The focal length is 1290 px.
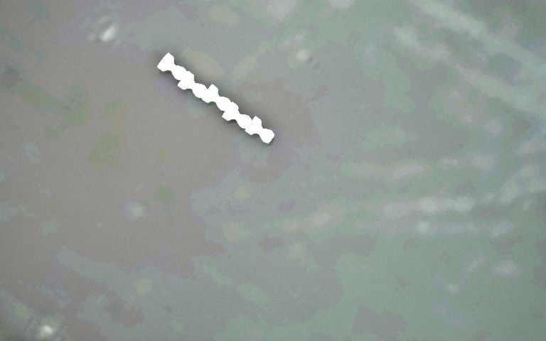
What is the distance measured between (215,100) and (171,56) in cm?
3.6

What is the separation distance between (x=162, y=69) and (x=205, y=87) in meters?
0.03

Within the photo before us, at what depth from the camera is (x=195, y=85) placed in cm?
75.3

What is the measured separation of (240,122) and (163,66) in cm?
5.6

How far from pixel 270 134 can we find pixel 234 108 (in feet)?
0.09

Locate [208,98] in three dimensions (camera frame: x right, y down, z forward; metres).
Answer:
(-0.038, -0.042, 0.751)

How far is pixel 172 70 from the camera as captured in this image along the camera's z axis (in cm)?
75.2

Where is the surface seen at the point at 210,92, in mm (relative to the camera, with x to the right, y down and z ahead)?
(-36, -45, 750)

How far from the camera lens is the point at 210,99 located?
75.2cm

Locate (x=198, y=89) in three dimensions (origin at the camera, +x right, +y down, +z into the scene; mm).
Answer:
(-43, -47, 751)

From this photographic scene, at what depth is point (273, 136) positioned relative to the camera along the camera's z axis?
0.75m

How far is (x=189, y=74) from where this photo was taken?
0.75 m

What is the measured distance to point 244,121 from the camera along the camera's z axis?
0.75 metres

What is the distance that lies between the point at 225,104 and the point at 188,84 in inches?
0.96

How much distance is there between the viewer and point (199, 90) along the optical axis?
2.464 ft

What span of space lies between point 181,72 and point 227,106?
0.109 ft

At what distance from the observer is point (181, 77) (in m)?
0.75

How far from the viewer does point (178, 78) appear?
0.75 metres
